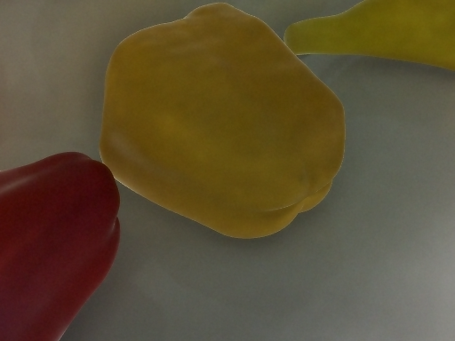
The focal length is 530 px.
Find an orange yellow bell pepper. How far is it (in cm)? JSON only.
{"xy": [253, 117], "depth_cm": 16.7}
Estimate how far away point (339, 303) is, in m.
0.17
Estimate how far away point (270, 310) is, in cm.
17.2
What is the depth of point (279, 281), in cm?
18.0
